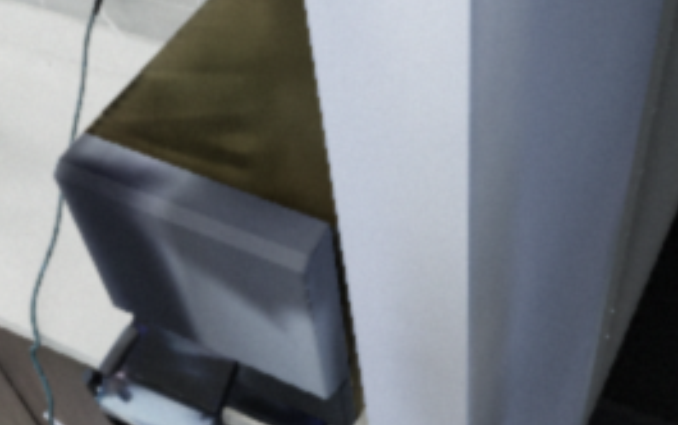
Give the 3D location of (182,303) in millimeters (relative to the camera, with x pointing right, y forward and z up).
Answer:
(-209, 1322, -122)

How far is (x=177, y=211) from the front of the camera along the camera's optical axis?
3.831ft

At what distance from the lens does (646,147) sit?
67.38 inches

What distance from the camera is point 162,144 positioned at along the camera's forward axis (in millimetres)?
1245

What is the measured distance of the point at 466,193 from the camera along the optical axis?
30.29 inches

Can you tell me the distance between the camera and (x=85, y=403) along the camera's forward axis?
1.829 meters

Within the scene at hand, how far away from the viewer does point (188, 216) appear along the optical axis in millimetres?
1162

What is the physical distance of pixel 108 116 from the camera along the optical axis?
4.232 ft

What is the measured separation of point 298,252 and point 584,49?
0.370m

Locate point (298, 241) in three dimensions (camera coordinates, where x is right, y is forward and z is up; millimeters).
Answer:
(-46, 1115, -34)

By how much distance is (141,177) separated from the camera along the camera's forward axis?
1.204 metres

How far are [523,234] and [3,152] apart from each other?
4.132 ft

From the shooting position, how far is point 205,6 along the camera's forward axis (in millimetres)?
1427

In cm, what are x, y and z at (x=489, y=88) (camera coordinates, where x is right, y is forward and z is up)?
(11.0, 73.3, 9.0)

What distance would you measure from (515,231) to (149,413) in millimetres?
730
